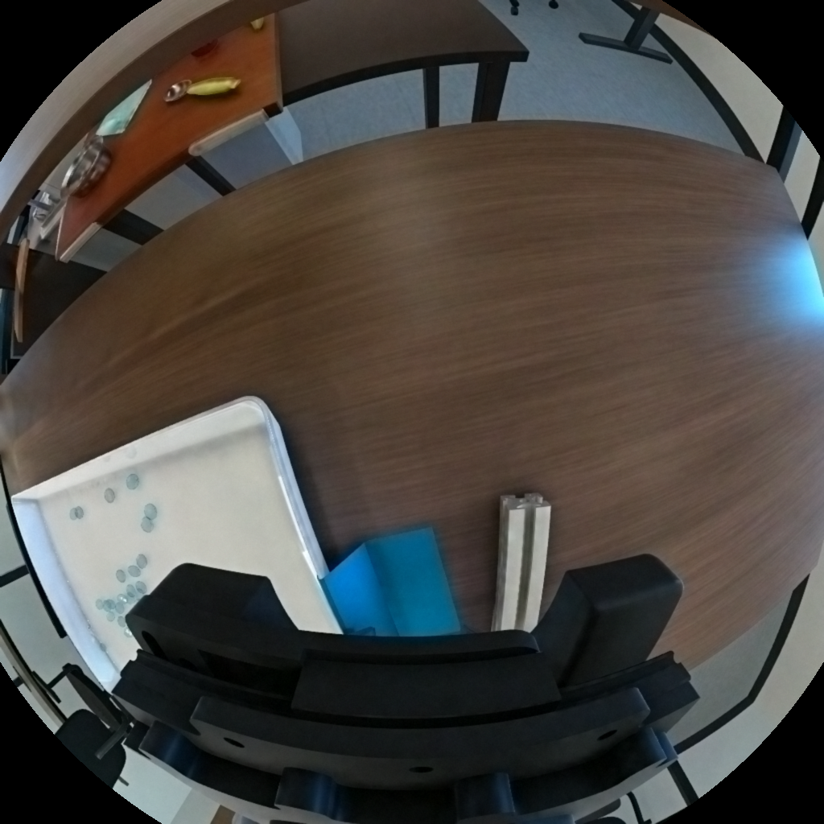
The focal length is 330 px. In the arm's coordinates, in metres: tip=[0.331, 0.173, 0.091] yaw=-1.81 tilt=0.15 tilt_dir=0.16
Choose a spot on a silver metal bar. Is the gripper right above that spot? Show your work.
Silver metal bar: pixel (519, 613)
Spot straight below the gripper: (420, 598)
Error right in the image ≈ 0.052 m
Error up in the image ≈ -0.002 m
Image right, in the arm's axes = (cos(yaw), sin(yaw)) = (cos(-1.81), sin(-1.81)) = (-0.237, -0.972)
Image up, in the arm's axes = (-sin(yaw), cos(yaw)) = (0.972, -0.237)
Move = error right · image right + error up · image up = 0.052 · (-0.237, -0.972) + (-0.002) · (0.972, -0.237) = (-0.014, -0.050) m
Target = tip + move = (0.331, 0.173) + (-0.014, -0.050) = (0.317, 0.123) m
Distance to move = √((-0.014)² + (-0.050)²) = 0.052 m
Lined up (within 0.02 m)? 0.052 ≥ 0.02, so no
